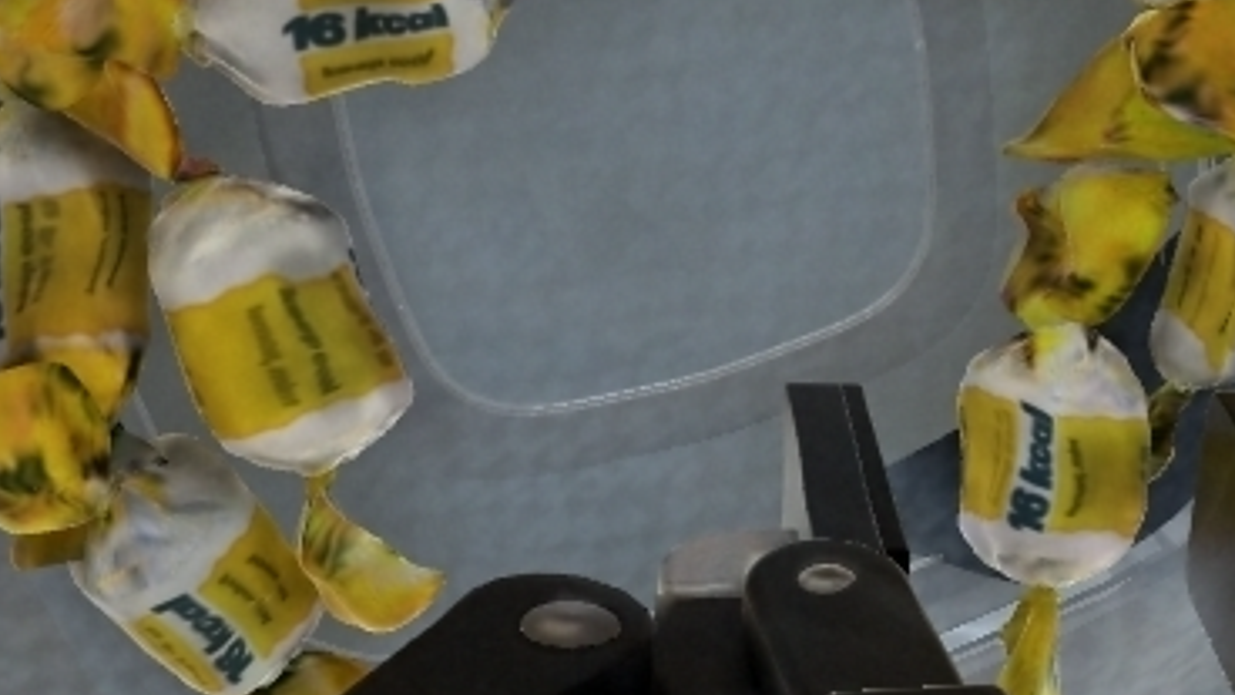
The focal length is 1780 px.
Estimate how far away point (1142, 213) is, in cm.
17.4
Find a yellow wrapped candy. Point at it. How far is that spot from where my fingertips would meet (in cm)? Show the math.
Where the fingertips would meet: pixel (1029, 488), depth ≈ 17.3 cm
Yellow wrapped candy: pixel (1052, 444), depth ≈ 17.2 cm
Ahead = object depth - fingertip depth = 17.2 - 17.3 = -0.1 cm
Right of the fingertips ≈ 0.2 cm
Down from the fingertips ≈ -0.4 cm
Straight-line distance = √(ahead² + right² + down²) = √((-0.1)² + 0.2² + (-0.4)²) = 0.5 cm
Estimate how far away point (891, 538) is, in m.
0.14
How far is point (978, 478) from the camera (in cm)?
17.9
